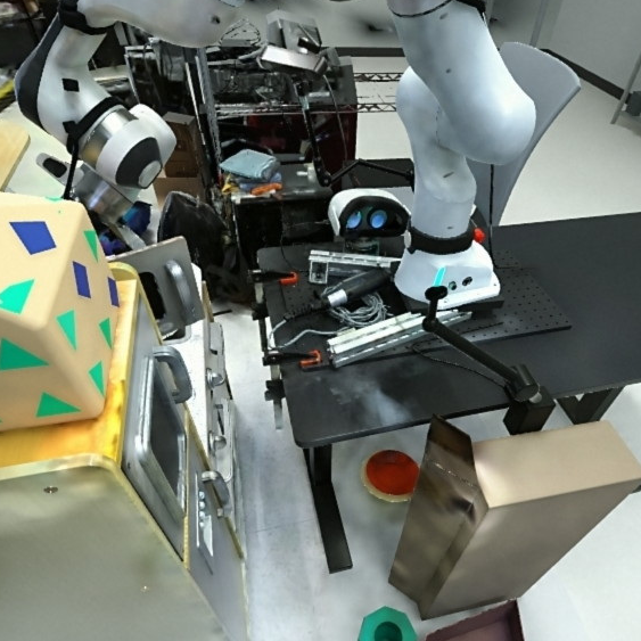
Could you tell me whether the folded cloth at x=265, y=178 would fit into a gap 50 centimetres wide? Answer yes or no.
Yes.
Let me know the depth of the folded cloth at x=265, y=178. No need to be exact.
~178 centimetres.
